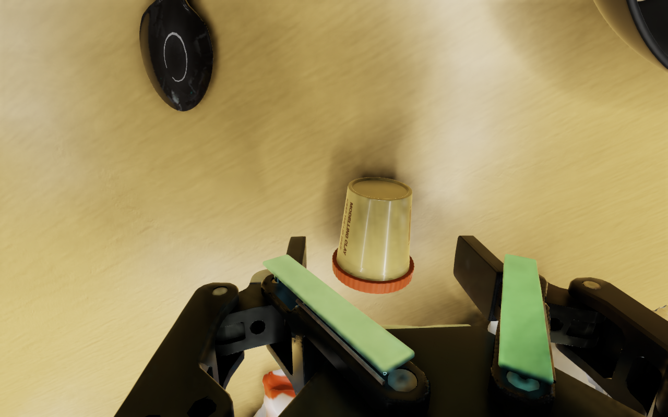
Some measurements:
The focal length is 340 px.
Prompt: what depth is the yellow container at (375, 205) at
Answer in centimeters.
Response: 17.9

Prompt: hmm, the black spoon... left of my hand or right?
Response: left

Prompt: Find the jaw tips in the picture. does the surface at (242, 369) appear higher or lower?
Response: lower

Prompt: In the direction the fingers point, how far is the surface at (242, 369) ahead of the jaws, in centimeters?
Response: 10.0

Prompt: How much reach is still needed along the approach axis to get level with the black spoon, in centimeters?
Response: 2.2

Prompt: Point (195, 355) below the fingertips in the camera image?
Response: yes

